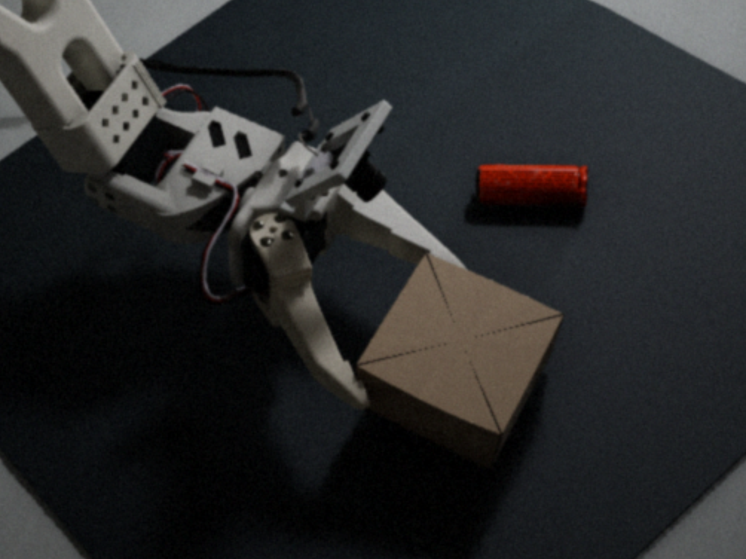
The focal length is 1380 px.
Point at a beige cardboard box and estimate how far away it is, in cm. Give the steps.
Location: (476, 382)
Opposite edges: (416, 434), (492, 281)
Apparent size = √((492 − 416)² + (434 − 281)²) = 171 px
Physical size ≈ 7.3 cm
Depth = focal length × physical size ÷ apparent size = 1380 × 7.3 ÷ 171 = 58.9 cm
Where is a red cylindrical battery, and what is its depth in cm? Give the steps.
Location: (511, 185)
Opposite edges: (475, 185), (586, 185)
Apparent size = 586 − 475 = 111 px
Physical size ≈ 5.2 cm
Depth = focal length × physical size ÷ apparent size = 1380 × 5.2 ÷ 111 = 64.6 cm
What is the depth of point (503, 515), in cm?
56.9
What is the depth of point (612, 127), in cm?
69.0
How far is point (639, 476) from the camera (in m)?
0.568
